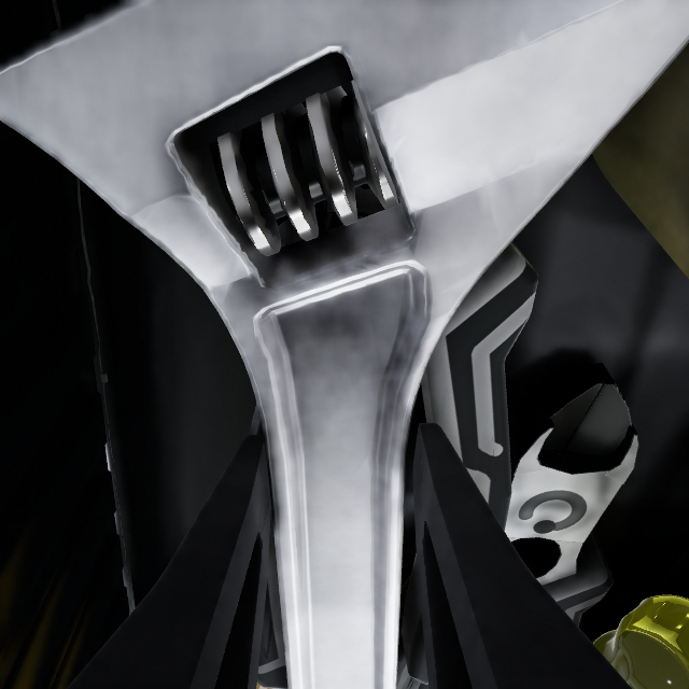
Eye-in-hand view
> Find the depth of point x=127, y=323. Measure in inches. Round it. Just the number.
5
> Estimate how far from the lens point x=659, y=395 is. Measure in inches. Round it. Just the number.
6
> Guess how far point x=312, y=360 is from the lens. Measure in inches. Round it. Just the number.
3
